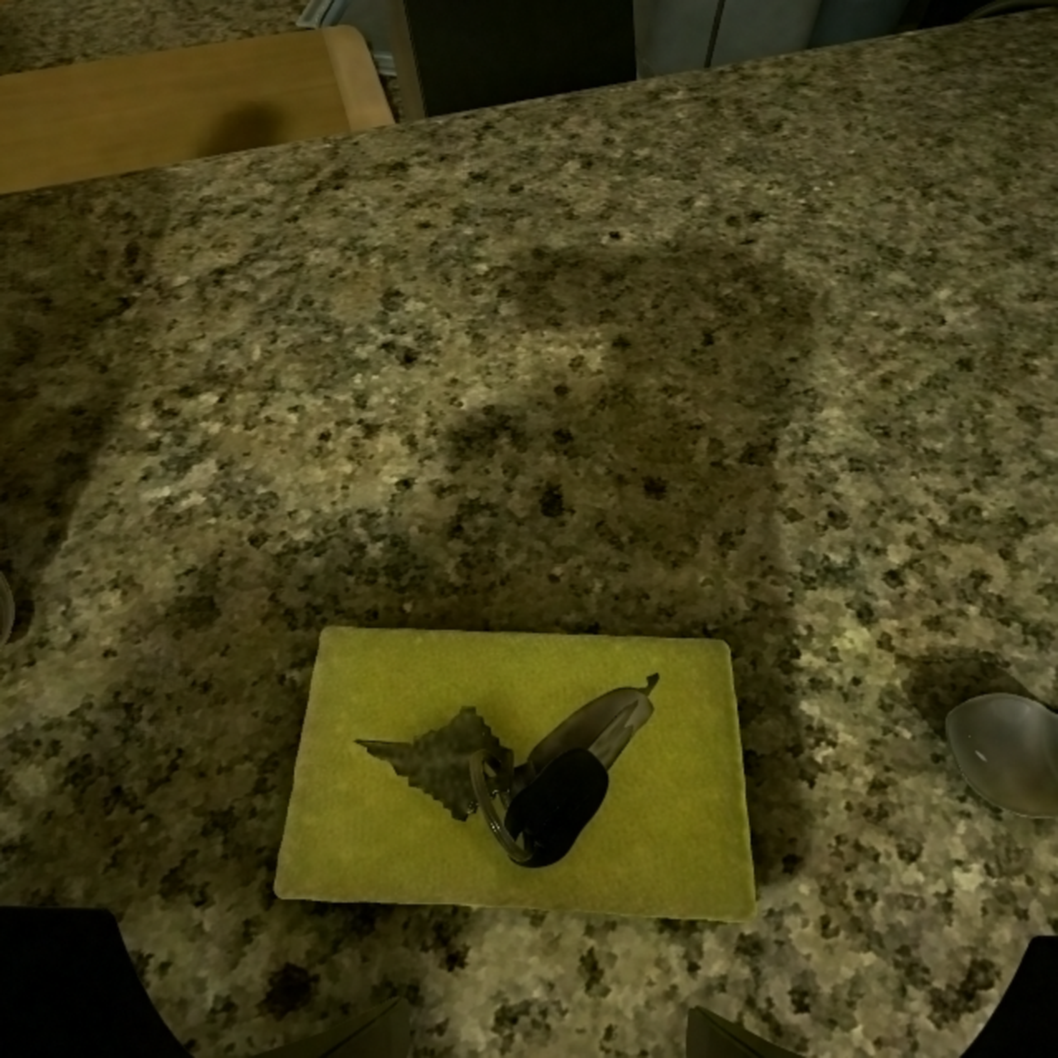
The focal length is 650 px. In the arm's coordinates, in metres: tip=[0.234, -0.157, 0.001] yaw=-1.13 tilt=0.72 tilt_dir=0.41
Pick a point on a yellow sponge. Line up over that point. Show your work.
Yellow sponge: at (676, 838)
Going straight down, the gripper lands at: (543, 994)
Offset right in the image: about 0.032 m
Offset up in the image: about 0.035 m
Image right, in the arm's axes = (cos(yaw), sin(yaw)) = (cos(-1.13), sin(-1.13)) = (0.427, -0.904)
Image up, in the arm's axes = (-sin(yaw), cos(yaw)) = (0.904, 0.427)
Move = offset right * image right + offset up * image up = 0.032 * (0.427, -0.904) + 0.035 * (0.904, 0.427) = (0.045, -0.014) m
Goal = tip + move = (0.234, -0.157) + (0.045, -0.014) = (0.279, -0.171) m
Distance to move = sqrt(0.045^2 + (-0.014)^2) = 0.047 m
Lined up already (within 0.02 m)? 0.047 >= 0.02, so no
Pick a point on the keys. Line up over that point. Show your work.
Keys: at (562, 777)
Going straight down, the gripper lands at: (543, 994)
Offset right in the image: about 0.004 m
Offset up in the image: about 0.048 m
Image right, in the arm's axes = (cos(yaw), sin(yaw)) = (cos(-1.13), sin(-1.13)) = (0.427, -0.904)
Image up, in the arm's axes = (-sin(yaw), cos(yaw)) = (0.904, 0.427)
Move = offset right * image right + offset up * image up = 0.004 * (0.427, -0.904) + 0.048 * (0.904, 0.427) = (0.045, 0.017) m
Goal = tip + move = (0.234, -0.157) + (0.045, 0.017) = (0.279, -0.140) m
Distance to move = sqrt(0.045^2 + 0.017^2) = 0.048 m
Lined up already (within 0.02 m)? 0.048 >= 0.02, so no
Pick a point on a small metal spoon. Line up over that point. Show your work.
Small metal spoon: at (1014, 752)
Going straight down, the gripper lands at: (543, 994)
Offset right in the image: about 0.129 m
Offset up in the image: about 0.058 m
Image right, in the arm's axes = (cos(yaw), sin(yaw)) = (cos(-1.13), sin(-1.13)) = (0.427, -0.904)
Image up, in the arm's axes = (-sin(yaw), cos(yaw)) = (0.904, 0.427)
Move = offset right * image right + offset up * image up = 0.129 * (0.427, -0.904) + 0.058 * (0.904, 0.427) = (0.108, -0.092) m
Goal = tip + move = (0.234, -0.157) + (0.108, -0.092) = (0.342, -0.249) m
Distance to move = sqrt(0.108^2 + (-0.092)^2) = 0.142 m
Lined up already (within 0.02 m)? 0.142 >= 0.02, so no
